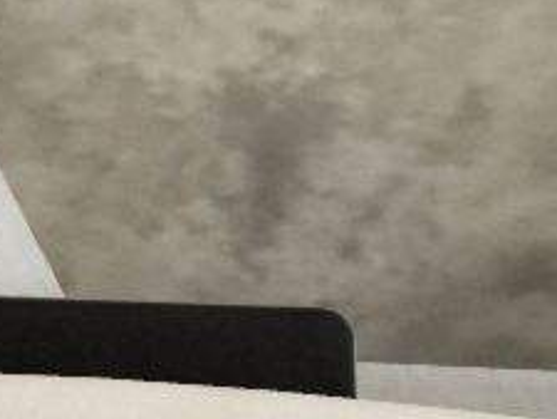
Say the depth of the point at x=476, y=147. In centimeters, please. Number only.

45.9

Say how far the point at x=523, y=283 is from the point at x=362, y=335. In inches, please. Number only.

2.7

